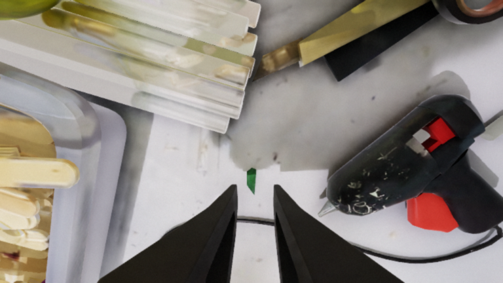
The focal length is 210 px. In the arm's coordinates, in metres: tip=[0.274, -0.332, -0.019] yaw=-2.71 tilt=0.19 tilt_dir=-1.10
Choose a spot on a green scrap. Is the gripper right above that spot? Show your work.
Green scrap: at (251, 172)
Spot straight below the gripper: (256, 178)
Offset right in the picture ~ -0.003 m
Offset up in the picture ~ 0.005 m
Picture right, in the arm's axes = (cos(yaw), sin(yaw)) = (cos(-2.71), sin(-2.71)) = (-0.908, -0.418)
Picture up, in the arm's axes = (-sin(yaw), cos(yaw)) = (0.418, -0.908)
Move = offset right * picture right + offset up * picture up = -0.003 * (-0.908, -0.418) + 0.005 * (0.418, -0.908) = (0.005, -0.003) m
Goal = tip + move = (0.274, -0.332) + (0.005, -0.003) = (0.279, -0.335) m
Distance to move = sqrt(0.005**2 + (-0.003)**2) = 0.006 m
Lined up (within 0.02 m)? 0.006 < 0.02, so yes
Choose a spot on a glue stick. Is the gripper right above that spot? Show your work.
Glue stick: at (125, 37)
Spot straight below the gripper: (256, 178)
Offset right in the picture ~ -0.060 m
Offset up in the picture ~ 0.082 m
Picture right, in the arm's axes = (cos(yaw), sin(yaw)) = (cos(-2.71), sin(-2.71)) = (-0.908, -0.418)
Picture up, in the arm's axes = (-sin(yaw), cos(yaw)) = (0.418, -0.908)
Move = offset right * picture right + offset up * picture up = -0.060 * (-0.908, -0.418) + 0.082 * (0.418, -0.908) = (0.089, -0.049) m
Goal = tip + move = (0.274, -0.332) + (0.089, -0.049) = (0.363, -0.381) m
Distance to move = sqrt(0.089**2 + (-0.049)**2) = 0.102 m
Lined up (within 0.02 m)? 0.102 >= 0.02, so no
